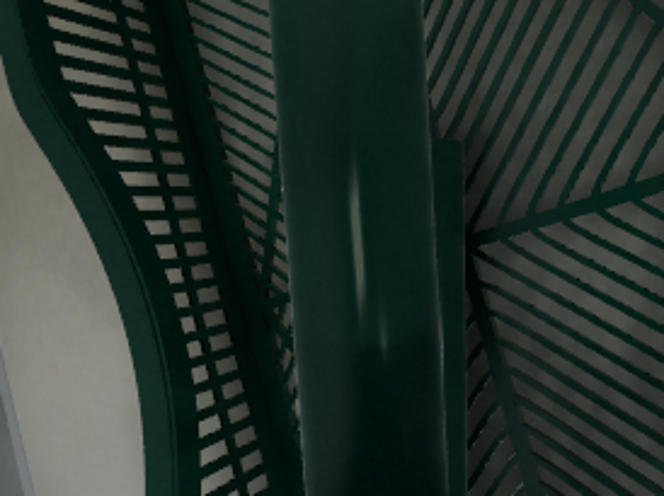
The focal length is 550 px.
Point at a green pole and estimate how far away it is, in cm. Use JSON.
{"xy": [371, 160], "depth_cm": 6.5}
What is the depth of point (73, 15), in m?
0.198
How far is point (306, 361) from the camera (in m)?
0.071
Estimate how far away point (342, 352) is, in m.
0.067
